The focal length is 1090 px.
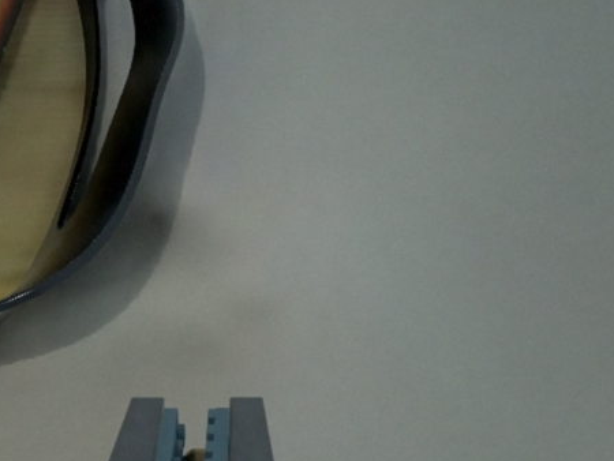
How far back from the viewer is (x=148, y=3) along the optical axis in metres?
0.416

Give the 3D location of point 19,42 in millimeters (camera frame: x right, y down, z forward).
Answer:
(-120, -78, 446)

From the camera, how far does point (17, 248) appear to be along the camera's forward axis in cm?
36.7

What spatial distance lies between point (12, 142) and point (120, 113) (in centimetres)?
5.7

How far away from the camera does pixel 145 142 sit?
13.65 inches

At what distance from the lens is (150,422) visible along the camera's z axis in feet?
0.489

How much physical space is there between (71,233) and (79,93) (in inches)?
4.05

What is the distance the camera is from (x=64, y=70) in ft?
1.423

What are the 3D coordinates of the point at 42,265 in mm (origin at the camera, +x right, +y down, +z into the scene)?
(-82, 11, 336)

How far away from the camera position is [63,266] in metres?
0.319

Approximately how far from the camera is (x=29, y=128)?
16.12 inches

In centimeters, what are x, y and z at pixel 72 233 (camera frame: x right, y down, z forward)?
(-7.3, 0.1, 33.8)

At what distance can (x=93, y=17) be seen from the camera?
44.5 centimetres

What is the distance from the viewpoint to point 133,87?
14.96 inches
